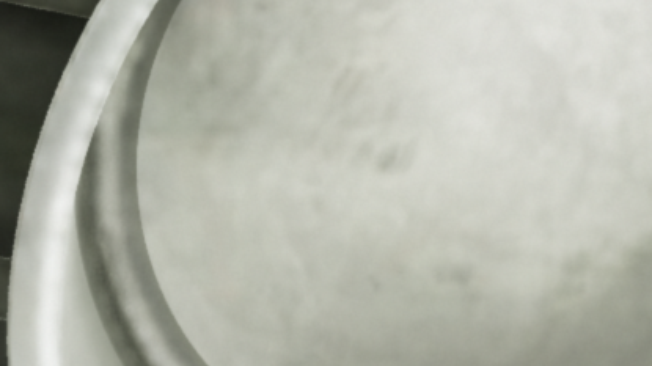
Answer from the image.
(1) More than 50 cm between the camera and the spot at 66,308?
Solution: nope
(2) Find out if the spot at 571,91 is farther than 35 cm from the camera
Solution: nope
(3) is the spot at 82,5 further away than 50 cm from cam
Solution: nope
(4) How far from the camera would you say the spot at 214,99 is?
Solution: 26.3 cm
(5) From the camera, how far is the spot at 98,173?
Solution: 26.1 cm
(6) Kindly provide the distance between the spot at 98,173 and the spot at 571,91.
Solution: 7.8 cm
(7) Find the distance between the spot at 30,129 and the camera.
Solution: 29.4 cm
(8) I need the actual distance from the spot at 66,308 to the spot at 479,197, not the on-screen one.
Solution: 8.7 cm
